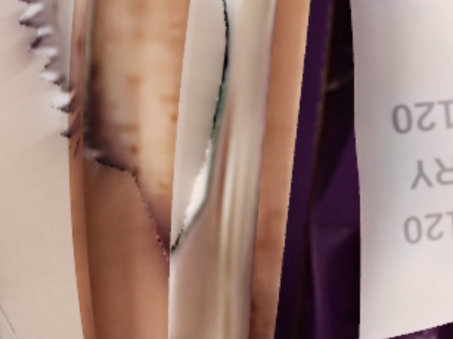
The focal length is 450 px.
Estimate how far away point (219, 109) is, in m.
0.099
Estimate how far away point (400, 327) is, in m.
0.136
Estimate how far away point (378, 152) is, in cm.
12.7
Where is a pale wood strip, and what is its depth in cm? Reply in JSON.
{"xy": [229, 75], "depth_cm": 9.7}
